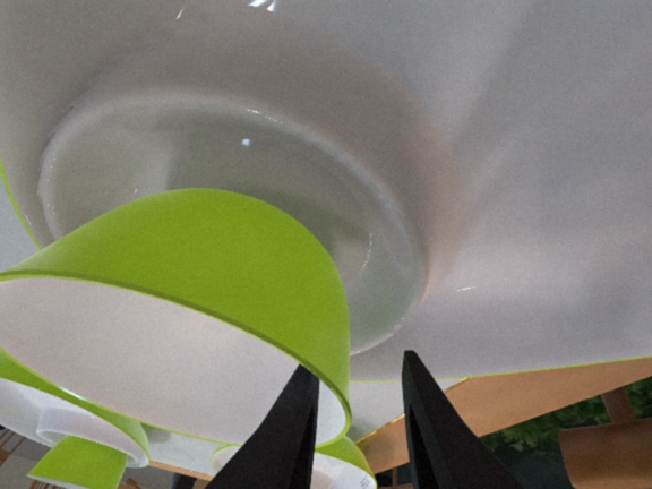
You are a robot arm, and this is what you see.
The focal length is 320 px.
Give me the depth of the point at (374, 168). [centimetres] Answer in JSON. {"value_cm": 8.6}
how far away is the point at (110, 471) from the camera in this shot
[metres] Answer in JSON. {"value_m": 0.481}
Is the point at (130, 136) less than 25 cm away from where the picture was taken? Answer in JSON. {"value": true}
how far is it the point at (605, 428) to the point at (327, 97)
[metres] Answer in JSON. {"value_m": 0.415}
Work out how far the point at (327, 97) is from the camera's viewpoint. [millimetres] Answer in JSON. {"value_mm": 86}
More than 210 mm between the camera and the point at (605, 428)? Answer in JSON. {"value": true}
